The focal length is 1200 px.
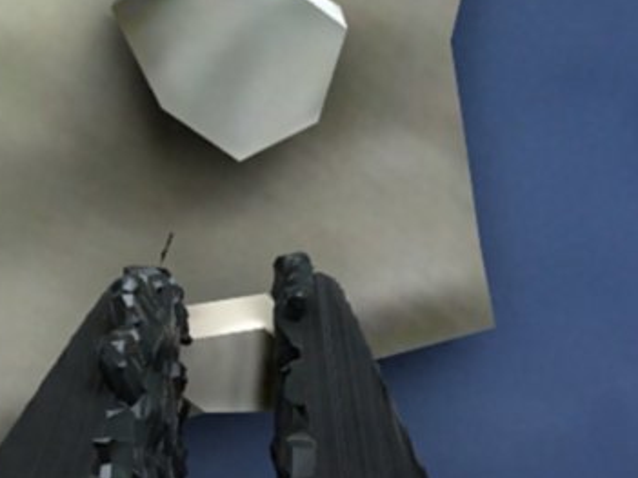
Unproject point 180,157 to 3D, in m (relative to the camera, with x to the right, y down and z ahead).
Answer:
(-0.012, -0.007, 0.108)

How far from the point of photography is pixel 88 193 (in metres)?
0.109

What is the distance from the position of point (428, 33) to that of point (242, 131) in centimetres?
1.9

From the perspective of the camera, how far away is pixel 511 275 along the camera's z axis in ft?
0.399

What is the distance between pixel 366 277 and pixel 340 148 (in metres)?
0.013

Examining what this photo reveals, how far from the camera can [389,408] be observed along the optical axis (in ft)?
0.245

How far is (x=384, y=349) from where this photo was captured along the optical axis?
11.7 centimetres

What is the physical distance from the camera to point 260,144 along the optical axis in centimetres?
9.9

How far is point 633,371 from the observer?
0.127 metres

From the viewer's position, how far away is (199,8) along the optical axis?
0.094 meters

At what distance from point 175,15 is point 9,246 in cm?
3.0

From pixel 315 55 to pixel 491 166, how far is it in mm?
27

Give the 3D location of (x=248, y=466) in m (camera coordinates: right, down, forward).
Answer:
(-0.008, 0.025, 0.131)

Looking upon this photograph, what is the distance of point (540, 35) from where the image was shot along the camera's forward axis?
111 millimetres

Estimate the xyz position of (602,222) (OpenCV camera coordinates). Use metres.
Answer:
(0.028, -0.002, 0.120)

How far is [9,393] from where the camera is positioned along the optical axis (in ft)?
0.382
